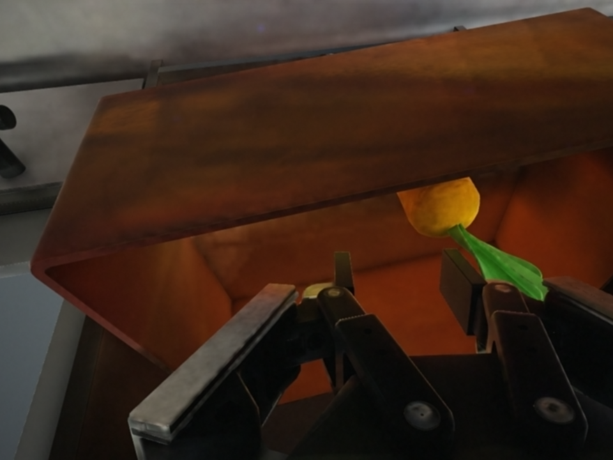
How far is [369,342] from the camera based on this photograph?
8.7 centimetres

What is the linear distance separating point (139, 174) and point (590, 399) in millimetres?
168

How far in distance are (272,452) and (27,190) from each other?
0.283m

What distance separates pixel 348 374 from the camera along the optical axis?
0.320ft

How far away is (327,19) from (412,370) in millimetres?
397

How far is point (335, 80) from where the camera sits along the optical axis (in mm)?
187

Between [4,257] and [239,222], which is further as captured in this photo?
[4,257]

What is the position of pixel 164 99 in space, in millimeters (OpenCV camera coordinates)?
(-74, -69, 197)

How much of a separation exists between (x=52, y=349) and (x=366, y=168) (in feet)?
0.609

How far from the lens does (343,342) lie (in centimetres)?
9.3

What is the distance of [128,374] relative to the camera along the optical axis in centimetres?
20.7

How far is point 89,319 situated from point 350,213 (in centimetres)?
19.9

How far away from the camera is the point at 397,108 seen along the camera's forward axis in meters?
0.163

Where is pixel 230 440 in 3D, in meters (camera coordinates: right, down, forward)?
(-0.014, 0.040, 0.070)

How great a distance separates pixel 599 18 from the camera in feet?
0.636

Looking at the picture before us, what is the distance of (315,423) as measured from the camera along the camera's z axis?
0.076 metres

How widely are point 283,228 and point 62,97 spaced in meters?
0.239

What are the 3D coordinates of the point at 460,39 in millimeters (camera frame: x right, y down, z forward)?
(89, -109, 199)

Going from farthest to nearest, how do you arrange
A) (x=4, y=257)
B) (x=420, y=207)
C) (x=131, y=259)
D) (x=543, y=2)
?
1. (x=543, y=2)
2. (x=4, y=257)
3. (x=131, y=259)
4. (x=420, y=207)

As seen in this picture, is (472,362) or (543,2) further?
(543,2)

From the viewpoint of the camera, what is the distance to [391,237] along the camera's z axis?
34.6 cm

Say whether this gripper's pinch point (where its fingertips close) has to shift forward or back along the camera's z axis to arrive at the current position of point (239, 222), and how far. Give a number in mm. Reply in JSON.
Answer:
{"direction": "back", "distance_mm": 31}

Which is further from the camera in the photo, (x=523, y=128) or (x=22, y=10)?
(x=22, y=10)

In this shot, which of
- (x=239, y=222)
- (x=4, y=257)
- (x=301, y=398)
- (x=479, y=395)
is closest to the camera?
(x=479, y=395)

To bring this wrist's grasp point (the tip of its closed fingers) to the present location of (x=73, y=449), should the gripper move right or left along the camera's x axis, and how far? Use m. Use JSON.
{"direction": "left", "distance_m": 0.137}

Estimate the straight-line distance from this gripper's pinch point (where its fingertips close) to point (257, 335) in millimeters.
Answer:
88

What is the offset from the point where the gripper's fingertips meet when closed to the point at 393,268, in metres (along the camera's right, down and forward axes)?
(0.052, 0.024, 0.211)
